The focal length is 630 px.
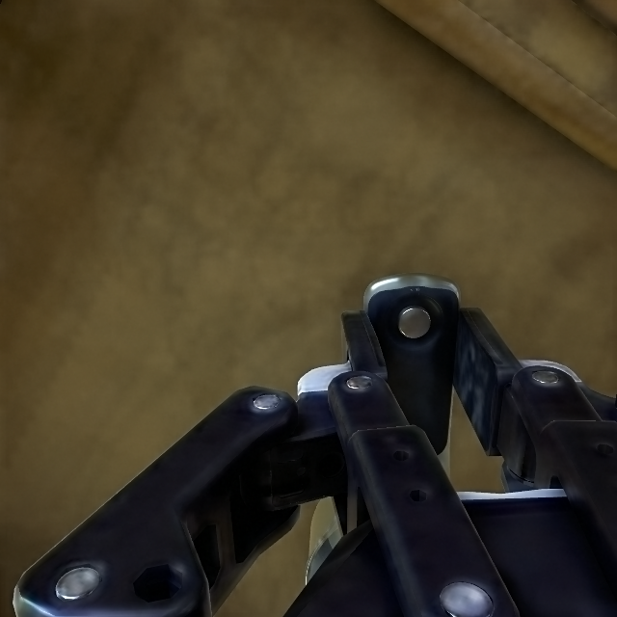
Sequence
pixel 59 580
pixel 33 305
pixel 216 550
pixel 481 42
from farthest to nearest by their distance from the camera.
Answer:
pixel 33 305, pixel 481 42, pixel 216 550, pixel 59 580

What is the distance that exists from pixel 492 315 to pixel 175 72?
134 millimetres

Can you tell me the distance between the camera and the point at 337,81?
0.194m

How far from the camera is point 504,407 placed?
0.133 metres

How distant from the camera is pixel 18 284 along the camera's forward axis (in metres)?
0.215

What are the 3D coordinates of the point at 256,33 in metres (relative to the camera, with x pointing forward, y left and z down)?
(0.188, 0.015, -0.082)

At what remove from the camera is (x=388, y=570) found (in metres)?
0.080

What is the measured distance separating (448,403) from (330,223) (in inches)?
2.91

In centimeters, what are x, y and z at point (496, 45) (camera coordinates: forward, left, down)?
(14.2, -4.2, -5.9)

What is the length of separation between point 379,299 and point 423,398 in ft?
0.102

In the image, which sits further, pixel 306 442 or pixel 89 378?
pixel 89 378

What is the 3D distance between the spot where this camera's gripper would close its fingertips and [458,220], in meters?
0.061

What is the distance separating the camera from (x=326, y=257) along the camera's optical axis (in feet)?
0.706

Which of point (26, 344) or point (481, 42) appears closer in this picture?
point (481, 42)

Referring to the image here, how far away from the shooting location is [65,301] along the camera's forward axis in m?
0.218

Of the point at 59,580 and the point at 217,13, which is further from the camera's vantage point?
the point at 217,13

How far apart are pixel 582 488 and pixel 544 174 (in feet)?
0.467

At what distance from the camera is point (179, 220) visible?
8.22 inches

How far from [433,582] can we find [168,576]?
34 millimetres

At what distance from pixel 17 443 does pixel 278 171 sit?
5.63 inches

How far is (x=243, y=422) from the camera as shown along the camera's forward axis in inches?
4.36

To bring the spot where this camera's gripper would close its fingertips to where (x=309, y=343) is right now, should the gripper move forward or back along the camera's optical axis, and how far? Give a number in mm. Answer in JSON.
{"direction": "forward", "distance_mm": 57}

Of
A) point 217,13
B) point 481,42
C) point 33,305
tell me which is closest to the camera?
point 481,42

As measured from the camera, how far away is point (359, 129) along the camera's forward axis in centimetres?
20.0

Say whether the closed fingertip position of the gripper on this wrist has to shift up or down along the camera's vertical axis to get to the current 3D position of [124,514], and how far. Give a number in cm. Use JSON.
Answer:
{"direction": "down", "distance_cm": 2.0}

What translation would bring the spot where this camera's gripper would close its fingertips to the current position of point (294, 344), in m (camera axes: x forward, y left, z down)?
(0.057, 0.032, 0.004)

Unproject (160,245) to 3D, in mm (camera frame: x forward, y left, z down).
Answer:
(212, 50, -21)
